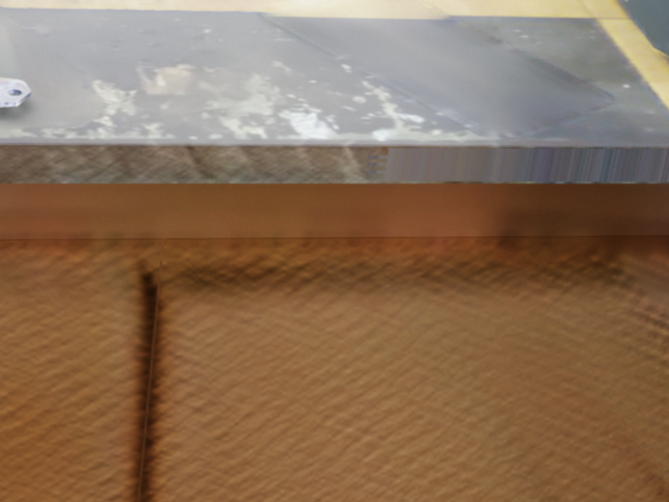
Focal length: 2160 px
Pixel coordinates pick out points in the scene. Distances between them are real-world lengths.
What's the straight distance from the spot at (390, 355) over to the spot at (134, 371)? About 117 millimeters
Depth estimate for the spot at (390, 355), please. About 977 millimeters
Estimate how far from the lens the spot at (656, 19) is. About 1027 millimeters
